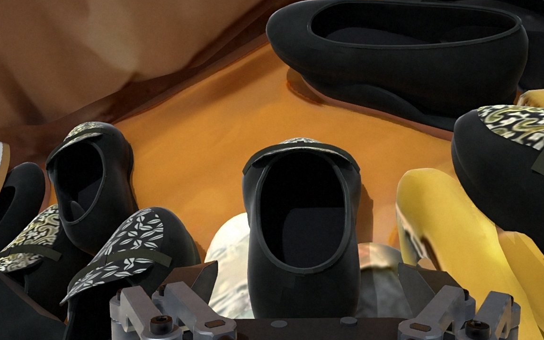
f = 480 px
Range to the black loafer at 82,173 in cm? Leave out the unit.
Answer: 55.7
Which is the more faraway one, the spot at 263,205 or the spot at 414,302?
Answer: spot at 263,205
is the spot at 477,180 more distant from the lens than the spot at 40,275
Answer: No
